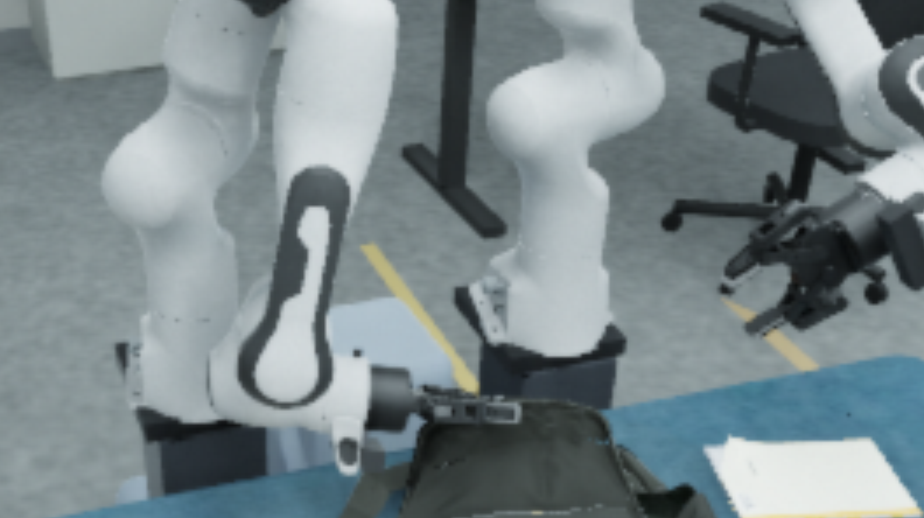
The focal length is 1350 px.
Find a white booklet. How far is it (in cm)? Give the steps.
Position in the image: (782, 491)
Edge pixels: (721, 481), (898, 481)
Span in the image = 898 - 721 = 177 px
Real span ≈ 20.8 cm
Depth = focal length × real span / span in the image = 1350 × 20.8 / 177 = 158.6 cm
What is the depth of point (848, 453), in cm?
164.4
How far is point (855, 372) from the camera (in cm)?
180.5
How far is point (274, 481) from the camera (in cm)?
162.7
